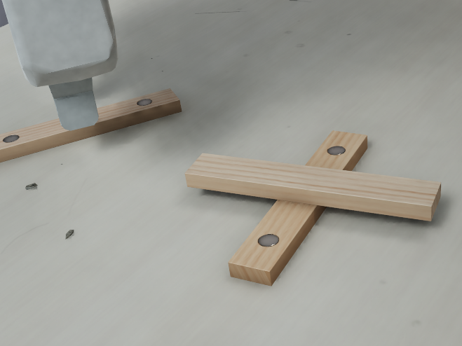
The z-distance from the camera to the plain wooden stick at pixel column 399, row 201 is 28.7 centimetres.
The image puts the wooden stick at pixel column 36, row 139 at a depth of 37.9 centimetres.
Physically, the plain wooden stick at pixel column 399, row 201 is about 10.7 centimetres in length.
